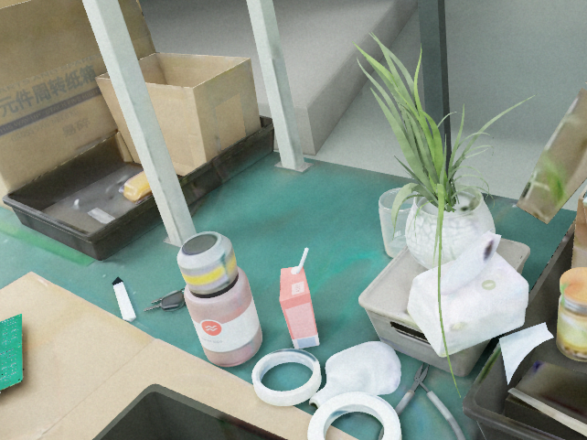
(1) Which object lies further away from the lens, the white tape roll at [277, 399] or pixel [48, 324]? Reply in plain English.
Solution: Between the white tape roll at [277, 399] and pixel [48, 324], the greater distance from the camera belongs to pixel [48, 324].
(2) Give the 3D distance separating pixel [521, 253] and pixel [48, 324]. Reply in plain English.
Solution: Pixel [521, 253] and pixel [48, 324] are 80 centimetres apart.
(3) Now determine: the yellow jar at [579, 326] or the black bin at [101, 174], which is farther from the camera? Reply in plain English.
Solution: As for the yellow jar at [579, 326] and the black bin at [101, 174], the farther away is the black bin.
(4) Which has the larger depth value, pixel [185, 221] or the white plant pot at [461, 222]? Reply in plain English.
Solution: Depth comparison of pixel [185, 221] and the white plant pot at [461, 222]: the farther is pixel [185, 221].
